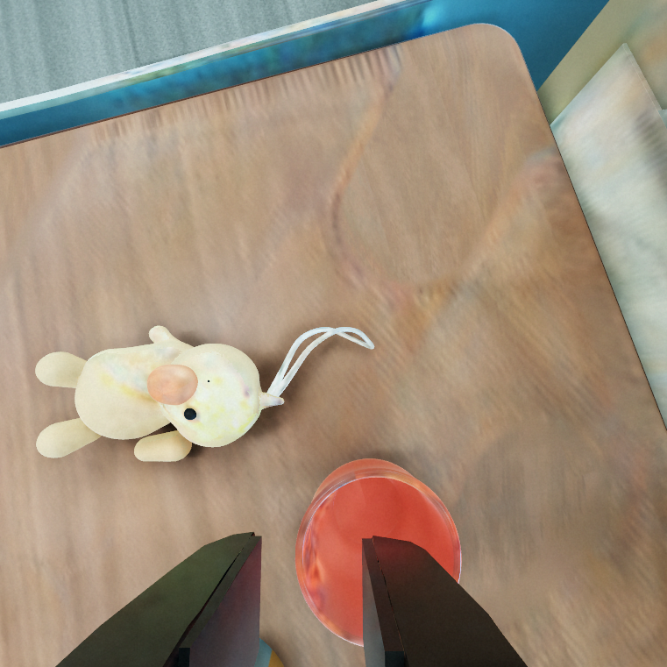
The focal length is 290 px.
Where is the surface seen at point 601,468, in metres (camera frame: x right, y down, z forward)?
(0.105, 0.053, 0.116)

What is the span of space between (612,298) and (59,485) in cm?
23.7

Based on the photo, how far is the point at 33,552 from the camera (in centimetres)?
11.3

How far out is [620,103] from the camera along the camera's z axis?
0.347ft

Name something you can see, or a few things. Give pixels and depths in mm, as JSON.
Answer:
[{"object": "yellow toy animal", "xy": [202, 387], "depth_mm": 87}]

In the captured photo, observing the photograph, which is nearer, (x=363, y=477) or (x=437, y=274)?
(x=363, y=477)

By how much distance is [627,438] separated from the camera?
117 millimetres

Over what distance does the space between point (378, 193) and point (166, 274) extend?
98 mm

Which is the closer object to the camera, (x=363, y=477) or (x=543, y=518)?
(x=363, y=477)

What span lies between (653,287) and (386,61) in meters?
0.15

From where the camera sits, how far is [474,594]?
0.365ft

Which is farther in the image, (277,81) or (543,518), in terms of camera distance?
(277,81)

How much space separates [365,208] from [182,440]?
0.12 m

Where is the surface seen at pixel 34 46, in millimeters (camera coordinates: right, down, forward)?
(-947, -910, 928)

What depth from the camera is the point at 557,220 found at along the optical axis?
12.7cm

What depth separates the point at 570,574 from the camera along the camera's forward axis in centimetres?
11.2

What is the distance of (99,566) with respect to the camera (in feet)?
0.37

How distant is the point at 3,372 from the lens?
12.1 cm
